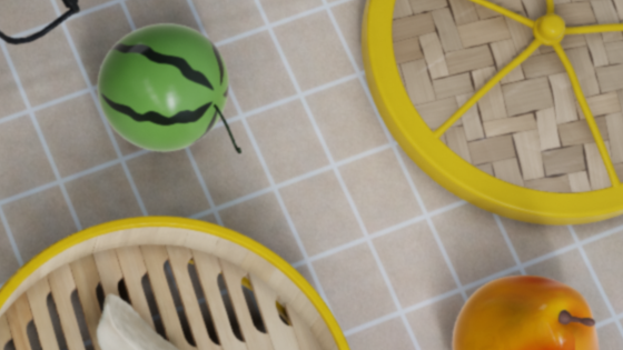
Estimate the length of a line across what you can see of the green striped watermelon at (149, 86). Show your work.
Physical size ≈ 7.4 cm
Edges: (97, 85), (229, 88)
Size in the image = √((229 − 97)² + (88 − 85)²) = 132 px
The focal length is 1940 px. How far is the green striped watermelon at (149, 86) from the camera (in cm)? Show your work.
Depth = focal length × physical size / size in the image = 1940 × 7.4 / 132 = 108.8 cm
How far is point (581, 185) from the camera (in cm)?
113.5
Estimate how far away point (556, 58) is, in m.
1.15
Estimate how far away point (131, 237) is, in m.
1.08
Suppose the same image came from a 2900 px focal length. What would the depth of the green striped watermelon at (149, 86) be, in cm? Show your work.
Depth = focal length × physical size / size in the image = 2900 × 7.4 / 132 = 162.6 cm
